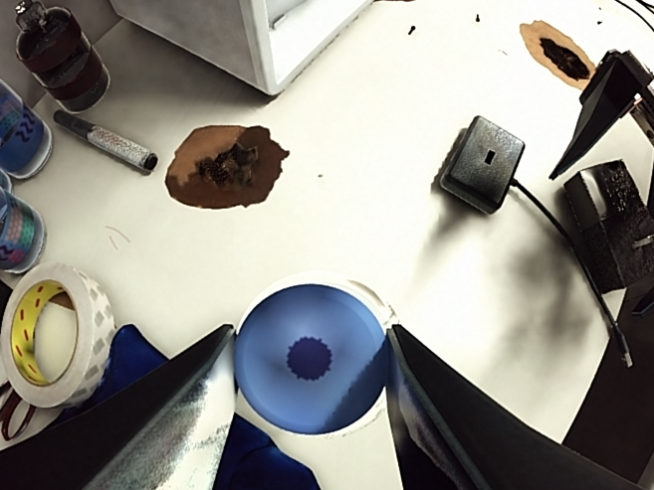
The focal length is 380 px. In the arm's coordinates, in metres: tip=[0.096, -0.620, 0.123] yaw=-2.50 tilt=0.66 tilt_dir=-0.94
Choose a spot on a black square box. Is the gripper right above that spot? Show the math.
Black square box: pixel (489, 162)
Where the gripper would land: (320, 341)
Error right in the picture ≈ 0.133 m
Error up in the picture ≈ 0.135 m
Picture right, in the arm's axes = (cos(yaw), sin(yaw)) = (cos(-2.50), sin(-2.50)) = (-0.801, -0.598)
Picture up, in the arm's axes = (-sin(yaw), cos(yaw)) = (0.598, -0.801)
Move = error right × picture right + error up × picture up = 0.133 × (-0.801, -0.598) + 0.135 × (0.598, -0.801) = (-0.026, -0.188) m
Target = tip + move = (0.096, -0.620) + (-0.026, -0.188) = (0.070, -0.808) m
Length of the move = √((-0.026)² + (-0.188)²) = 0.190 m
Lined up (within 0.02 m)? 0.190 ≥ 0.02, so no
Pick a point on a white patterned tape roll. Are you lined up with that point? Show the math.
White patterned tape roll: pixel (39, 292)
Where the gripper would land: (320, 341)
Error right in the picture ≈ -0.230 m
Error up in the picture ≈ 0.016 m
Picture right, in the arm's axes = (cos(yaw), sin(yaw)) = (cos(-2.50), sin(-2.50)) = (-0.801, -0.598)
Picture up, in the arm's axes = (-sin(yaw), cos(yaw)) = (0.598, -0.801)
Move = error right × picture right + error up × picture up = -0.230 × (-0.801, -0.598) + 0.016 × (0.598, -0.801) = (0.194, 0.125) m
Target = tip + move = (0.096, -0.620) + (0.194, 0.125) = (0.290, -0.495) m
Length of the move = √(0.194² + 0.125²) = 0.231 m
Lined up (within 0.02 m)? 0.231 ≥ 0.02, so no
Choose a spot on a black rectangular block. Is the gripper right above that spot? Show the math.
Black rectangular block: pixel (597, 212)
Where the gripper would land: (320, 341)
Error right in the picture ≈ 0.221 m
Error up in the picture ≈ 0.086 m
Picture right, in the arm's axes = (cos(yaw), sin(yaw)) = (cos(-2.50), sin(-2.50)) = (-0.801, -0.598)
Picture up, in the arm's axes = (-sin(yaw), cos(yaw)) = (0.598, -0.801)
Move = error right × picture right + error up × picture up = 0.221 × (-0.801, -0.598) + 0.086 × (0.598, -0.801) = (-0.126, -0.201) m
Target = tip + move = (0.096, -0.620) + (-0.126, -0.201) = (-0.030, -0.821) m
Length of the move = √((-0.126)² + (-0.201)²) = 0.237 m
Lined up (within 0.02 m)? 0.237 ≥ 0.02, so no
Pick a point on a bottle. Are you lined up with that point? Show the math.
Bottle: pixel (81, 85)
Where the gripper would land: (320, 341)
Error right in the picture ≈ -0.227 m
Error up in the picture ≈ 0.203 m
Picture right, in the arm's axes = (cos(yaw), sin(yaw)) = (cos(-2.50), sin(-2.50)) = (-0.801, -0.598)
Picture up, in the arm's axes = (-sin(yaw), cos(yaw)) = (0.598, -0.801)
Move = error right × picture right + error up × picture up = -0.227 × (-0.801, -0.598) + 0.203 × (0.598, -0.801) = (0.303, -0.027) m
Target = tip + move = (0.096, -0.620) + (0.303, -0.027) = (0.399, -0.647) m
Length of the move = √(0.303² + (-0.027)²) = 0.304 m
Lined up (within 0.02 m)? 0.304 ≥ 0.02, so no
